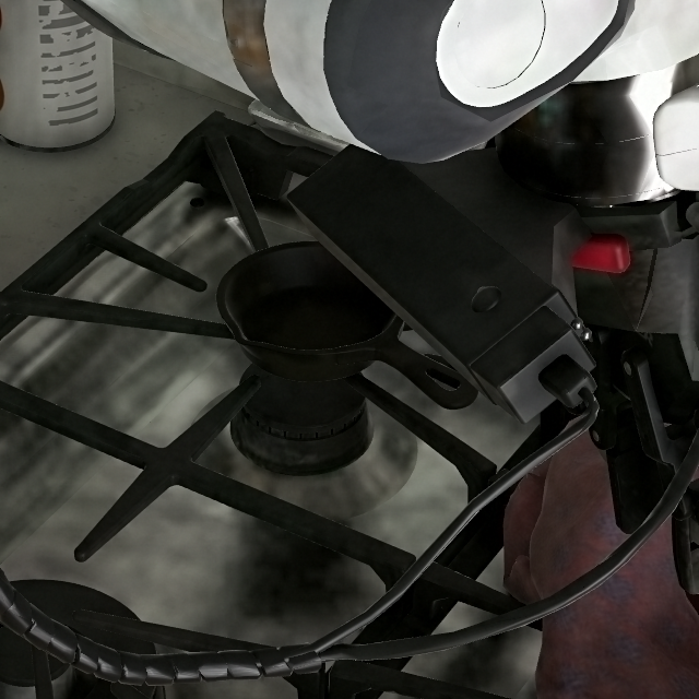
(1) is the point at [12, 644] nearer to camera compared to the point at [117, 236]
Return a boolean.
Solution: true
(2) How far does the point at [107, 514] sit from the small black pan at [285, 285], in feet? Answer in a sentence.
Solution: distance from the small black pan at [285, 285] to the point at [107, 514] is roughly 0.6 feet
(3) How far back from the lens is the small black pan at [285, 285], in feet? Answer in a sentence.
Solution: The small black pan at [285, 285] lies at roughly 4.5 feet from the camera.
(4) From where this photo was taken, how far away is the point at [604, 93], in feet? Answer in a sentence.
Solution: Relative to the camera, the point at [604, 93] sits at a depth of 2.8 feet.
(5) How far is the point at [128, 605] located from the point at [12, 644], in feet? Answer in a sentence.
Solution: The distance separating the point at [128, 605] and the point at [12, 644] is roughly 0.3 feet.
(6) Give the depth of the point at [128, 605] relative to the camera. Use feet. Answer in a sentence.
Solution: The camera is separated from the point at [128, 605] by 4.3 feet.
(7) What's the camera's distance to the point at [107, 514], in feet? Answer in a sentence.
Solution: In this image, the depth of the point at [107, 514] is roughly 4.1 feet.
(8) Is the separation between the point at [71, 429] and the camera under 3 feet? Return a boolean.
Solution: false
